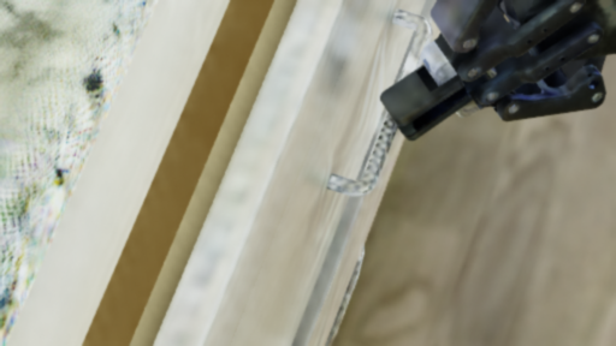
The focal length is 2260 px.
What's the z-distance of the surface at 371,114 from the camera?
approximately 1.143 m
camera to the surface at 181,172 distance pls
approximately 1.181 m
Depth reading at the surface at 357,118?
approximately 1.107 m
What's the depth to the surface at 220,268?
approximately 0.880 m
